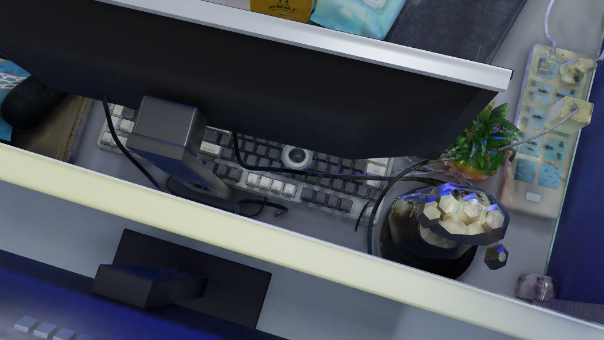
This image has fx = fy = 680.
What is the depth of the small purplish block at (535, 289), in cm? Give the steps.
Actual span ~ 3.6 cm
Edge pixels: (534, 300), (538, 275)
Apparent span = sqrt((538 - 534)**2 + (300 - 275)**2) = 25 px
Depth = focal length * actual span / apparent span = 680 * 3.6 / 25 = 97.9 cm
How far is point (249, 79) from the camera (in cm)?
63.1
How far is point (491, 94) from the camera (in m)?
0.582
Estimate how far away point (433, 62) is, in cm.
53.8
